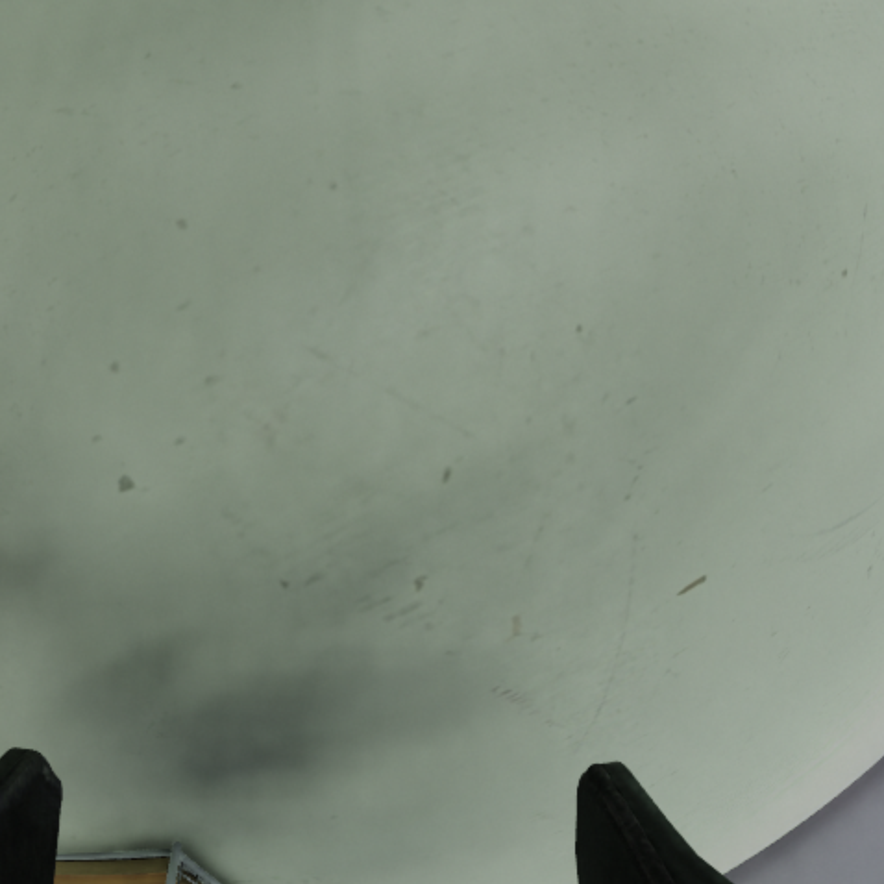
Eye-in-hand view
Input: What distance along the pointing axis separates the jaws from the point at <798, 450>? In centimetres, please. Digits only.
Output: 8.7
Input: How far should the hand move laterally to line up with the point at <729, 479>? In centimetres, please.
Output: right 12.8
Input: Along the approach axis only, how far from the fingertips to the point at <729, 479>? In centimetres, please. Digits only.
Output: 8.6
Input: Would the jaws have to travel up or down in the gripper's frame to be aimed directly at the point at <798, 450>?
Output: up
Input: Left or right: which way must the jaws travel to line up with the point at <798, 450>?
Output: right
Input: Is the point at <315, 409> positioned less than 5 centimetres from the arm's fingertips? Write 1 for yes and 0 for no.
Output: 0
